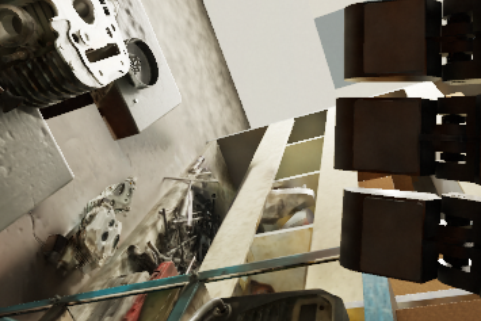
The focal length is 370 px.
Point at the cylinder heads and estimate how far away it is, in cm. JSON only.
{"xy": [91, 248], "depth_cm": 105.5}
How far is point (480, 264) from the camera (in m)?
0.126
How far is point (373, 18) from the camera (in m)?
0.137
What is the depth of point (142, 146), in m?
1.586
